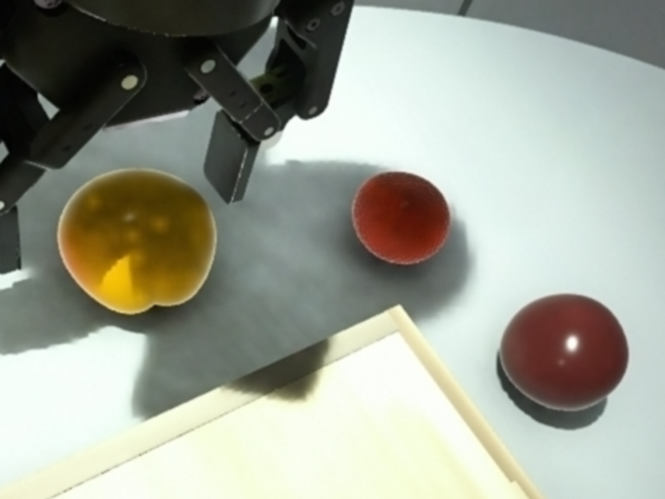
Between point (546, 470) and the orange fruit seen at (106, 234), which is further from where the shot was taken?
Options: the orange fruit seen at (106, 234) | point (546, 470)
point (546, 470)
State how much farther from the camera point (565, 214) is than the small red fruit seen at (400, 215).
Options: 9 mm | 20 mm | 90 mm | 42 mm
90 mm
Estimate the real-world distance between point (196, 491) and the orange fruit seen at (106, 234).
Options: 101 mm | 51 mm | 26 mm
101 mm
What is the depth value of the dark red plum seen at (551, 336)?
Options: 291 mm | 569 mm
291 mm
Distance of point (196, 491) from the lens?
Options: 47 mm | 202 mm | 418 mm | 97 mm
202 mm
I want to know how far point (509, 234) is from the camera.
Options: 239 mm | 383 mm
383 mm
